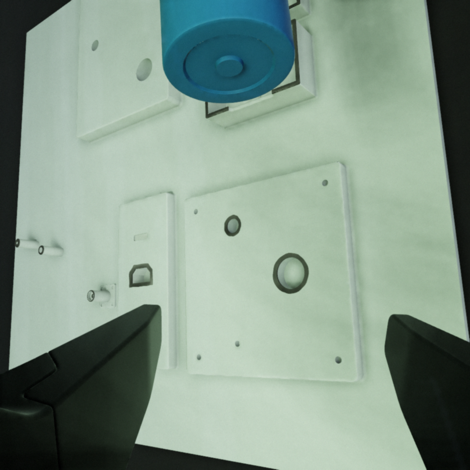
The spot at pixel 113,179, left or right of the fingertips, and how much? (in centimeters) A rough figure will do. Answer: left: 11
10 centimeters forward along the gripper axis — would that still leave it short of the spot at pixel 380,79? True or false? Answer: True.
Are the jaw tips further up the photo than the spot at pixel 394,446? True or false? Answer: True.
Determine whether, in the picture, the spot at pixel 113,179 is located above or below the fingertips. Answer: Above.
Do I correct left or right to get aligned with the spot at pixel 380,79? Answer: right
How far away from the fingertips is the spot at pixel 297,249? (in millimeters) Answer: 140
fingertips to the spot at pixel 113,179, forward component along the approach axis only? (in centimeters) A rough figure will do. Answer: 26
